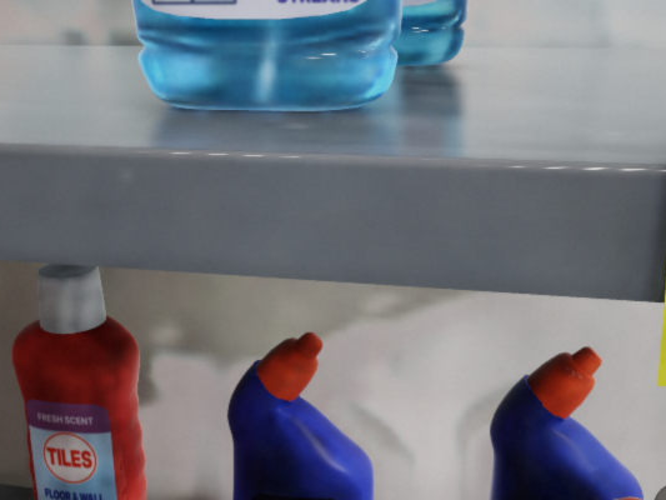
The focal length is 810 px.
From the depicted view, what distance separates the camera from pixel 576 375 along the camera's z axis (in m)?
0.462

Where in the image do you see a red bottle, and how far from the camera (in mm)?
[91,444], 523 mm

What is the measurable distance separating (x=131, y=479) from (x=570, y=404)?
0.286m

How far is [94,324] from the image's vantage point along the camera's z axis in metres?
0.513

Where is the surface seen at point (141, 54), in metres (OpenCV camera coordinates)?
(-0.061, -0.063, 0.260)

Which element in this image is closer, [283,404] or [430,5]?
[430,5]

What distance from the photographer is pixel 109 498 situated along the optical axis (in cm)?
53.6

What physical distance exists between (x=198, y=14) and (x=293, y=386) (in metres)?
0.289

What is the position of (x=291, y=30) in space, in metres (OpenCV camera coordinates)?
(-0.012, -0.065, 0.242)

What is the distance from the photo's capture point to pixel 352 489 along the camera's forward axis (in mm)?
500

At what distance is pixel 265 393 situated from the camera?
491mm

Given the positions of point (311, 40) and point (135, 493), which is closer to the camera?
point (311, 40)

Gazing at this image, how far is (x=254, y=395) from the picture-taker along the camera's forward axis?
19.42 inches

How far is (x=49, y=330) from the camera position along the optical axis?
0.507 m

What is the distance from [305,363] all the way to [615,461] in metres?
0.193

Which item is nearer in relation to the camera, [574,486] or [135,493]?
[574,486]

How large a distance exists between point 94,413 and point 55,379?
0.032 meters

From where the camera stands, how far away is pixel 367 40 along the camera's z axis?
245 millimetres
